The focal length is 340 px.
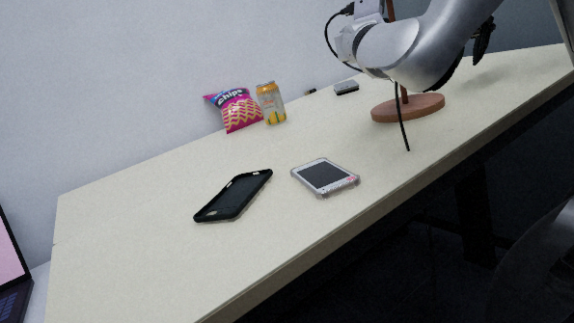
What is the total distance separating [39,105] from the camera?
873mm

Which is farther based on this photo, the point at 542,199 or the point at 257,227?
the point at 542,199

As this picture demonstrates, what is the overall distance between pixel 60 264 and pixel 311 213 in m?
0.372

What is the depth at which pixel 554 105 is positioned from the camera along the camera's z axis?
2.165ft

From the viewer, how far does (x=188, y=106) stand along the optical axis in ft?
3.525

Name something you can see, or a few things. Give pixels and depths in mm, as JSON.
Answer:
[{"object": "black phone case", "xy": [247, 182], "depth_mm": 580}, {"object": "grey phone", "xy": [351, 84], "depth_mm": 1109}, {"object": "white smartphone", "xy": [330, 183], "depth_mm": 463}]

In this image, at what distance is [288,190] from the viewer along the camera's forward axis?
507 millimetres

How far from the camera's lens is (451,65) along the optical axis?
0.372 m

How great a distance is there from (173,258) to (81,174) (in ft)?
2.238

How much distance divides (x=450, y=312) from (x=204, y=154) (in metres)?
0.972

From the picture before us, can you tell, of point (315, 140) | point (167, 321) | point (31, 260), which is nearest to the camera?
point (167, 321)

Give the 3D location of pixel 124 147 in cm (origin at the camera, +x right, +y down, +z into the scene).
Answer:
(-46.7, -4.2, 99.1)

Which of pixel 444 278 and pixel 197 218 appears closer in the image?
pixel 197 218

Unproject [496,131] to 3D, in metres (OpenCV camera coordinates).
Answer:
(0.321, -0.046, 0.530)

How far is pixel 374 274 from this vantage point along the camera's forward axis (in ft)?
4.760

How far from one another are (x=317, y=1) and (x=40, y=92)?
3.111ft

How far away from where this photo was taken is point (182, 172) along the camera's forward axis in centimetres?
77.7

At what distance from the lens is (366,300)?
1.331 m
